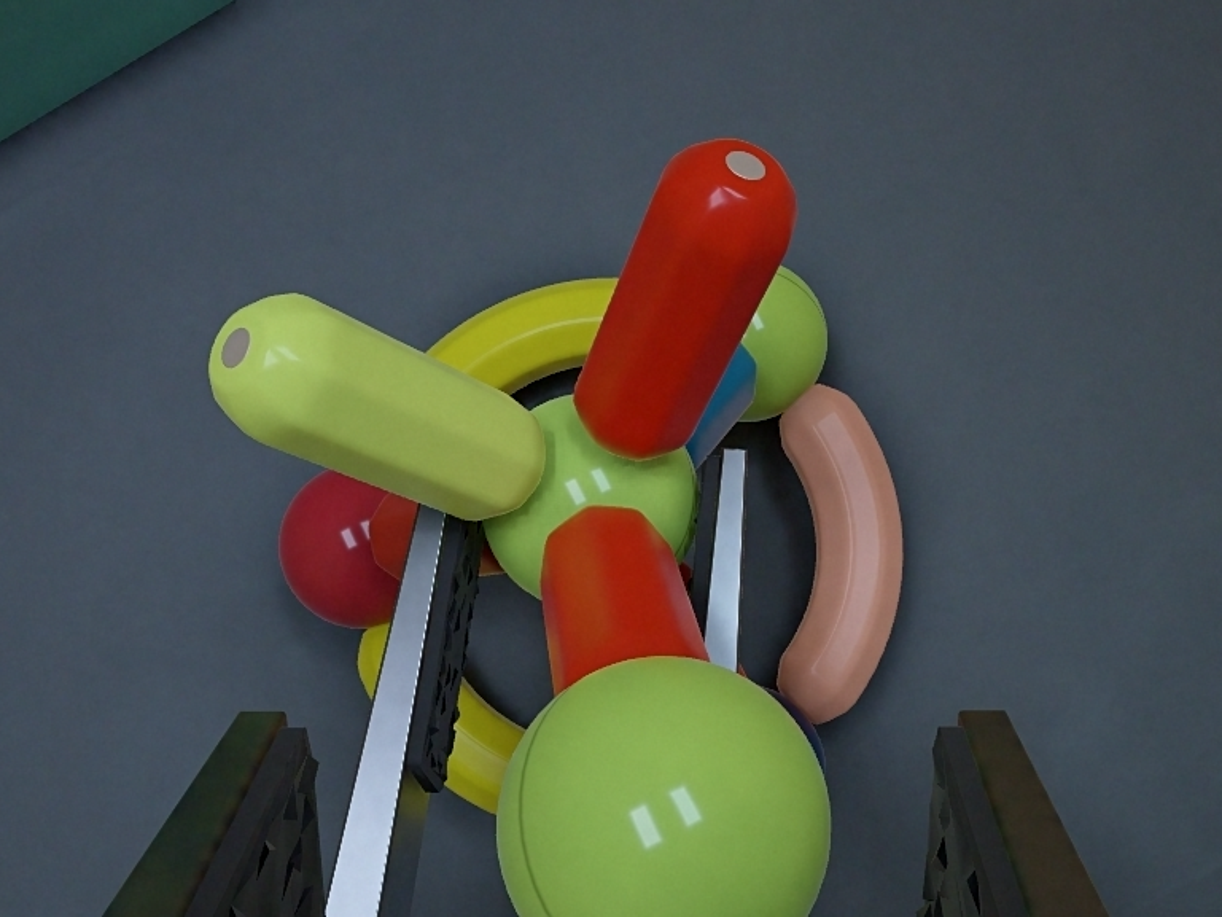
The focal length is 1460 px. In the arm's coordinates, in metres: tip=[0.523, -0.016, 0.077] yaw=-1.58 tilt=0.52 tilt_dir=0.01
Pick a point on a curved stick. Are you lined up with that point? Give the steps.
Curved stick: pixel (831, 682)
Spot straight below the gripper: (627, 827)
Offset right in the picture ≈ 0.032 m
Offset up in the picture ≈ 0.016 m
Picture right, in the arm's axes = (cos(yaw), sin(yaw)) = (cos(-1.58), sin(-1.58)) = (-0.009, -1.000)
Picture up, in the arm's axes = (-sin(yaw), cos(yaw)) = (1.000, -0.009)
Move = offset right × picture right + offset up × picture up = 0.032 × (-0.009, -1.000) + 0.016 × (1.000, -0.009) = (0.016, -0.032) m
Goal = tip + move = (0.523, -0.016) + (0.016, -0.032) = (0.539, -0.048) m
Distance to move = √(0.016² + (-0.032)²) = 0.036 m
Lined up (within 0.02 m)? 0.036 ≥ 0.02, so no
